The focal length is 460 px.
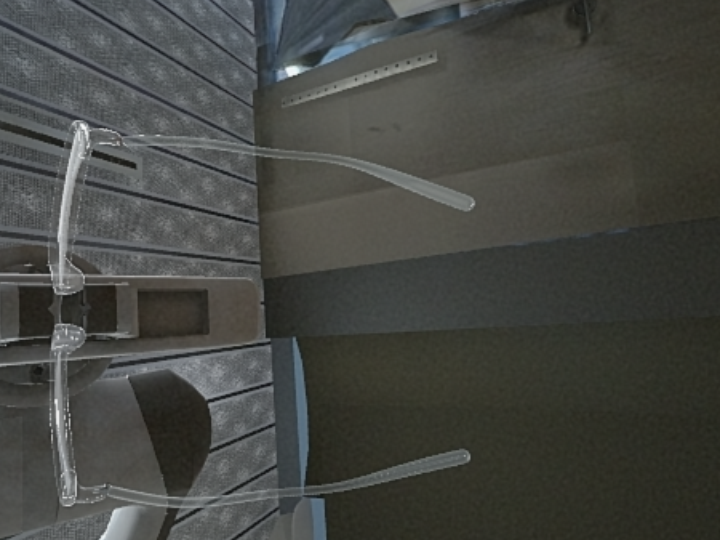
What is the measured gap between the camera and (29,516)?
0.265 m

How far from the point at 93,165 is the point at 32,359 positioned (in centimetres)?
153.1

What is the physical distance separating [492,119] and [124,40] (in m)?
1.395

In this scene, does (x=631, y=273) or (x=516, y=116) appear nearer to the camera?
(x=631, y=273)

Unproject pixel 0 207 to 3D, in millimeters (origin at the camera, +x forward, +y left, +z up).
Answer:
(1182, 974, 169)

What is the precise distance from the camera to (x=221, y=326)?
0.742 feet

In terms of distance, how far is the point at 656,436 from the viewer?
1.595 m

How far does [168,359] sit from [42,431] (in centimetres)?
148.9

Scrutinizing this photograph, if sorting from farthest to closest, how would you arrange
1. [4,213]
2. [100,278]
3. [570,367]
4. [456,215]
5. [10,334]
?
[456,215] > [570,367] > [4,213] > [100,278] > [10,334]

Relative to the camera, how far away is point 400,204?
197.9cm

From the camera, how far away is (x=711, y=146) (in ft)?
5.180

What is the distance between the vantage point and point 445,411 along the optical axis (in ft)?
6.157

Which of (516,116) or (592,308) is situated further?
(516,116)

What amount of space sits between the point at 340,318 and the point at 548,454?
0.965 m

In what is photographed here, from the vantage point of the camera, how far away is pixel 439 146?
1.934 metres

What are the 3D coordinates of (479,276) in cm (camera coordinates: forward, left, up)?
(183.4, -45.5, -2.9)

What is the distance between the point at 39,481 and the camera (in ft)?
0.865
